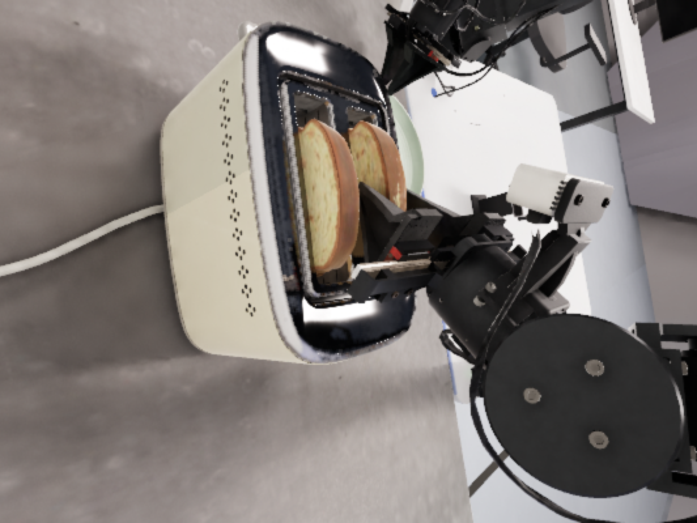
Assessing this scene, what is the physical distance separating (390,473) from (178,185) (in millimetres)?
465

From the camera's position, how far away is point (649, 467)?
128 millimetres

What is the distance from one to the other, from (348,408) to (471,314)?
13.38 inches

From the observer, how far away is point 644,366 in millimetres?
135

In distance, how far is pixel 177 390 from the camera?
374mm

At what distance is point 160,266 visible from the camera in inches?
14.84

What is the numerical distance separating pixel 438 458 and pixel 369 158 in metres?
0.530

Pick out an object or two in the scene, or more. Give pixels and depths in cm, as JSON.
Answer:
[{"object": "bread slice", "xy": [338, 209], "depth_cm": 25.0}]

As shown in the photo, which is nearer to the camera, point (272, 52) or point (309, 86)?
point (272, 52)

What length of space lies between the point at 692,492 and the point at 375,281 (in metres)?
0.164

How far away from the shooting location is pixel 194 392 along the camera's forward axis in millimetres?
384

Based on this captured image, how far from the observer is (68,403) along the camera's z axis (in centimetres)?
31.6

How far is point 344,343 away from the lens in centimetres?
28.2

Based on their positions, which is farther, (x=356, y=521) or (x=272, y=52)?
(x=356, y=521)

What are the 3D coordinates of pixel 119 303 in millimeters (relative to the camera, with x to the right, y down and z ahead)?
(-200, 37, 350)

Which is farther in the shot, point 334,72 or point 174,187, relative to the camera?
point 174,187

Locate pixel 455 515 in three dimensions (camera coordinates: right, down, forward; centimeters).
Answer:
(17.3, 41.0, 64.6)

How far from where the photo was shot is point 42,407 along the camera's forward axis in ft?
1.000
